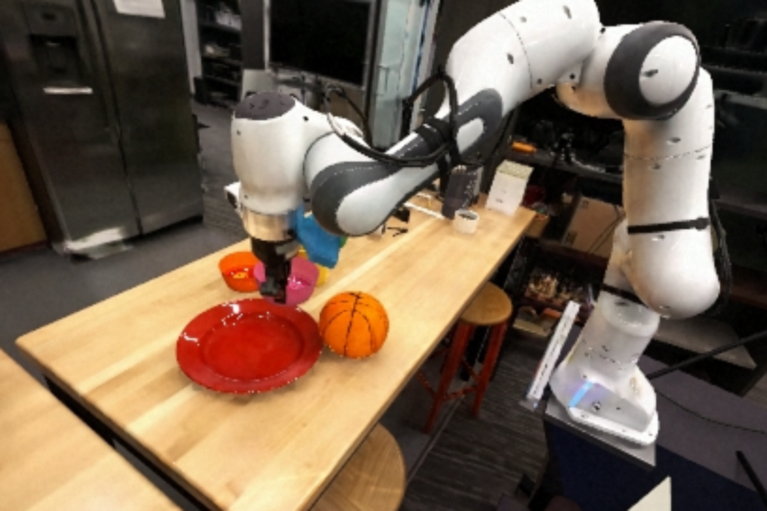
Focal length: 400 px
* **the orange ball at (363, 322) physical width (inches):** 5.3
